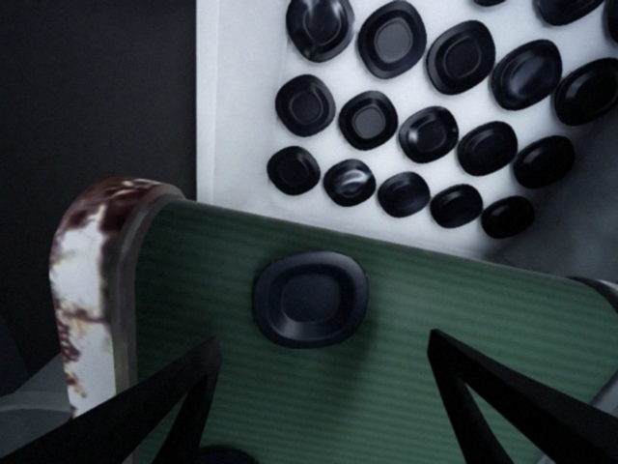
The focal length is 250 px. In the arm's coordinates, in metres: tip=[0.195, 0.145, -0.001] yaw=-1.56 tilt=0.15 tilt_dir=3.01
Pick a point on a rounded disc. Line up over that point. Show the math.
Rounded disc: pixel (329, 282)
Going straight down, the gripper lands at: (321, 288)
Offset right in the picture ≈ 0.004 m
Offset up in the picture ≈ 0.004 m
Picture right, in the arm's axes = (cos(yaw), sin(yaw)) = (cos(-1.56), sin(-1.56)) = (0.011, -1.000)
Picture up, in the arm's axes = (-sin(yaw), cos(yaw)) = (1.000, 0.011)
Move = offset right × picture right + offset up × picture up = 0.004 × (0.011, -1.000) + 0.004 × (1.000, 0.011) = (0.004, -0.004) m
Target = tip + move = (0.195, 0.145) + (0.004, -0.004) = (0.199, 0.141) m
Length of the move = √(0.004² + (-0.004)²) = 0.006 m
Lined up already (within 0.02 m)? 0.006 < 0.02, so yes
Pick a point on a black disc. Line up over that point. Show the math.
Black disc: pixel (401, 27)
Going straight down, the gripper lands at: (321, 288)
Offset right in the picture ≈ 0.079 m
Offset up in the picture ≈ 0.148 m
Picture right, in the arm's axes = (cos(yaw), sin(yaw)) = (cos(-1.56), sin(-1.56)) = (0.011, -1.000)
Picture up, in the arm's axes = (-sin(yaw), cos(yaw)) = (1.000, 0.011)
Move = offset right × picture right + offset up × picture up = 0.079 × (0.011, -1.000) + 0.148 × (1.000, 0.011) = (0.149, -0.077) m
Target = tip + move = (0.195, 0.145) + (0.149, -0.077) = (0.344, 0.068) m
Length of the move = √(0.149² + (-0.077)²) = 0.168 m
Lined up already (within 0.02 m)? 0.168 ≥ 0.02, so no
